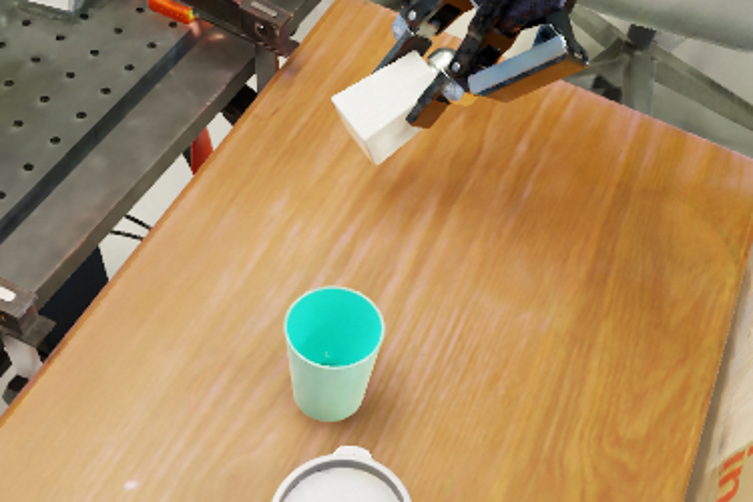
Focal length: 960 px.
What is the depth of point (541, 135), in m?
0.676
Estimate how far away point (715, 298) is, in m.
0.626
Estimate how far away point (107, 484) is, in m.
0.477
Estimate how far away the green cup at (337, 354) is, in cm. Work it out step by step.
Actual size ≈ 4.4 cm
Endpoints: (287, 354), (377, 354)
Size in pixels = 377 - 287 = 90 px
Distance from the camera = focal length · actual size / size in pixels = 960 · 4.4 / 90 = 46.9 cm
